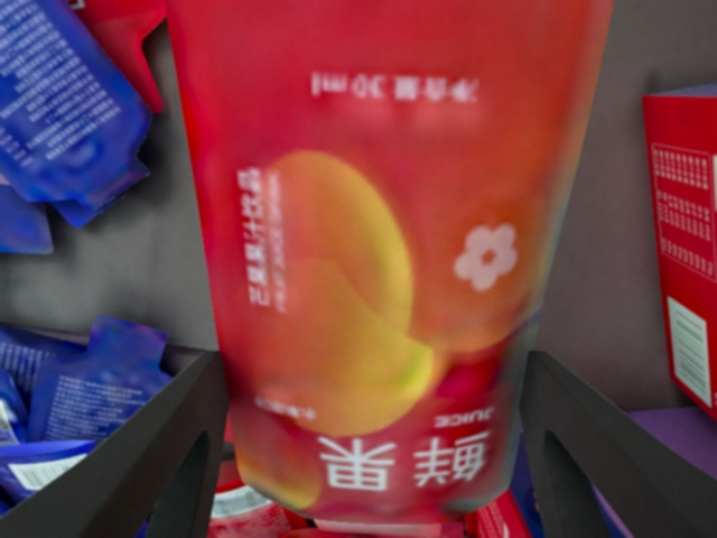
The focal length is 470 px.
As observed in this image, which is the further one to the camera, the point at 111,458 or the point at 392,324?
the point at 392,324

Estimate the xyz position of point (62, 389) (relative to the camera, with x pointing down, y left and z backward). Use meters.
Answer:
(0.058, 0.142, -0.226)

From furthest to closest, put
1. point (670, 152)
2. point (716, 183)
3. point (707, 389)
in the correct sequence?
point (707, 389) > point (670, 152) > point (716, 183)

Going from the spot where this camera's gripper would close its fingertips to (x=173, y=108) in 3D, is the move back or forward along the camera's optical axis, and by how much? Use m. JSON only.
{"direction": "forward", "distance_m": 0.095}

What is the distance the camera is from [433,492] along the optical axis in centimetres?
10.6

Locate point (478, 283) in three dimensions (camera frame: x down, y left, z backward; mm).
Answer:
(2, -21, -80)

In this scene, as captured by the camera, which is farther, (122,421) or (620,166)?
(122,421)

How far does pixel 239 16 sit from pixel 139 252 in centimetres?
17.6

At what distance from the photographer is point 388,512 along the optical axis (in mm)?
109

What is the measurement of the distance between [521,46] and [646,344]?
225 mm

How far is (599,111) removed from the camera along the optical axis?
19.7 cm

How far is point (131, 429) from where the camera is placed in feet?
0.221

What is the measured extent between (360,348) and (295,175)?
0.107 ft

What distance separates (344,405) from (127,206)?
0.163 metres

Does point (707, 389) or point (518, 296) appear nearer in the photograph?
point (518, 296)

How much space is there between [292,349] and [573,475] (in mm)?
55

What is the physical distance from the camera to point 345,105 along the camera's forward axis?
67mm

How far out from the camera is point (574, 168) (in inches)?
3.13

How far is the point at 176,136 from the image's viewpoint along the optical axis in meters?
0.198

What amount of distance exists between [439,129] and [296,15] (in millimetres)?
25

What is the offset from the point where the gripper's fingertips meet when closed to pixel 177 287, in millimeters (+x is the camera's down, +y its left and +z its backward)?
(-12, 89, -126)

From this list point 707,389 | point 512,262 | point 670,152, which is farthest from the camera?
point 707,389

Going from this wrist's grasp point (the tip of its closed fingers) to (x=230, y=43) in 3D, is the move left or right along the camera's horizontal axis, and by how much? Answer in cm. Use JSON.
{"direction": "left", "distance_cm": 2.2}

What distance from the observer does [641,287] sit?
0.751ft

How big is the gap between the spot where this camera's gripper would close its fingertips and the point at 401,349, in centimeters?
1.6

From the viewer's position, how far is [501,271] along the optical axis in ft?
0.268

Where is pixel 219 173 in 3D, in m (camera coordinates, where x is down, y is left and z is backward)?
(-0.016, 0.023, -0.077)
